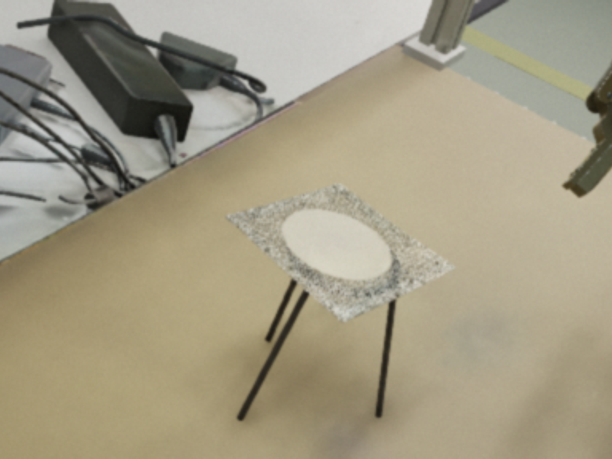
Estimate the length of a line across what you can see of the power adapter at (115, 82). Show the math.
Physical size: about 7.5 cm
Edge pixels: (95, 99), (152, 54)
Size in pixels = sqrt((152 - 95)^2 + (99 - 54)^2) = 73 px
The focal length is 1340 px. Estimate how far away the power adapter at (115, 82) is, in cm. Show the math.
Depth = focal length * physical size / size in pixels = 1340 * 7.5 / 73 = 137.7 cm
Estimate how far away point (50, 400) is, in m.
0.94
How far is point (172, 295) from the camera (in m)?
1.08
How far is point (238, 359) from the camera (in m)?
1.04
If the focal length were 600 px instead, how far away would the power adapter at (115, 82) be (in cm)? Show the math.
Depth = focal length * physical size / size in pixels = 600 * 7.5 / 73 = 61.6 cm
